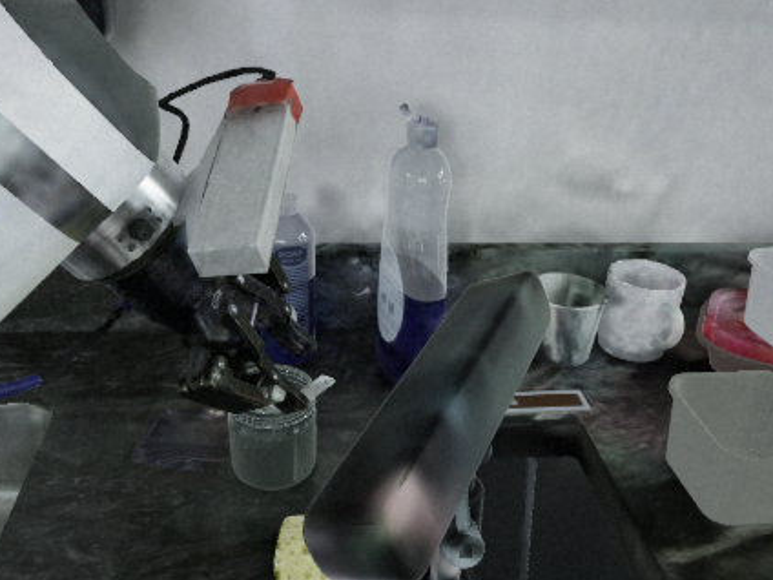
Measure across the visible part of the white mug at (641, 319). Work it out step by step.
Physical span ≈ 11.8 cm
Edge pixels: (634, 360), (653, 260)
Apparent span = sqrt((653 - 634)^2 + (360 - 260)^2) = 102 px
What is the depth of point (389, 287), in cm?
76.2
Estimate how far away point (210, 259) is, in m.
0.383
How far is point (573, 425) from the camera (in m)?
0.747
